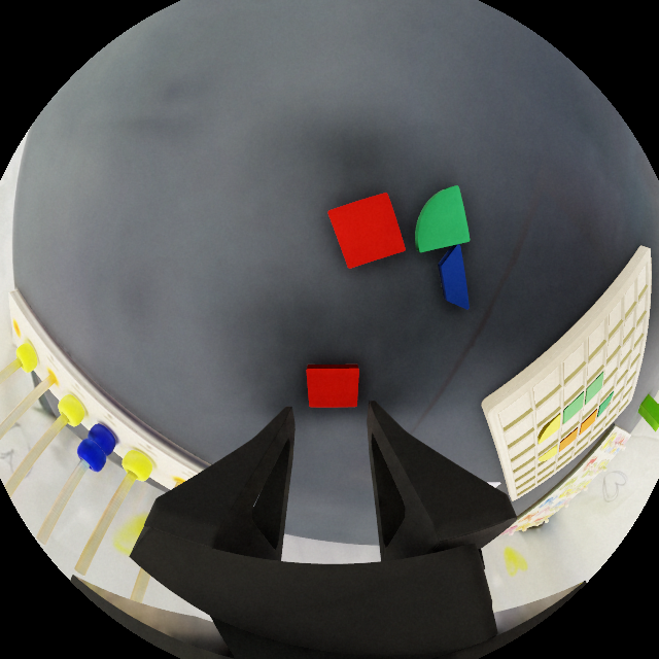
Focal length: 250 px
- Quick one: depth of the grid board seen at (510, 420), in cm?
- Depth: 13.1 cm.
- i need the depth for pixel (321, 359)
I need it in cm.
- Somewhere near 12.0 cm.
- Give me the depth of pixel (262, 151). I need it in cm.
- Pixel (262, 151) sits about 8.1 cm away.
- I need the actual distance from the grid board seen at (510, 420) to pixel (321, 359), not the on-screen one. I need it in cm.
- Best guess: 13.6 cm.
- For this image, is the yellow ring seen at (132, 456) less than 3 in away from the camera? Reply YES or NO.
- NO
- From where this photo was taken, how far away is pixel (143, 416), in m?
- The depth is 0.145 m.
